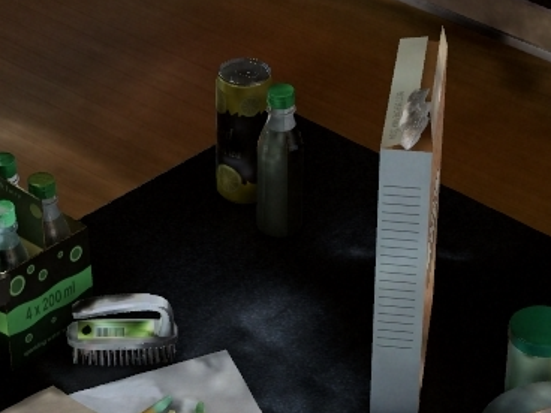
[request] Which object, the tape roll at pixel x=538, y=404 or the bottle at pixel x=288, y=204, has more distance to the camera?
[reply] The bottle
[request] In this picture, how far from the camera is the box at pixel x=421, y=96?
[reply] 1.77 m
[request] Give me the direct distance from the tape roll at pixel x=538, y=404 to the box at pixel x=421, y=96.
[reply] 0.30 m
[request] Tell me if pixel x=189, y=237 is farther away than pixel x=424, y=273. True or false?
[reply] True
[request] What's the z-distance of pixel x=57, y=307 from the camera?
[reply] 1.94 m
